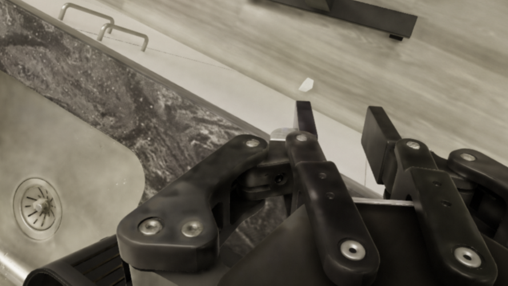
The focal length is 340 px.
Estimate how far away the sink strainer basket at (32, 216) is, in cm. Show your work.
True size: about 8.3 cm
Opposite edges: (39, 186), (39, 230)
Size in pixels = 230 - 186 = 44 px
Depth = focal length * true size / size in pixels = 340 * 8.3 / 44 = 64.1 cm
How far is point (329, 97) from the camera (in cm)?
120.1
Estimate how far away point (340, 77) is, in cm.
118.8
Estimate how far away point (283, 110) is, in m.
0.73
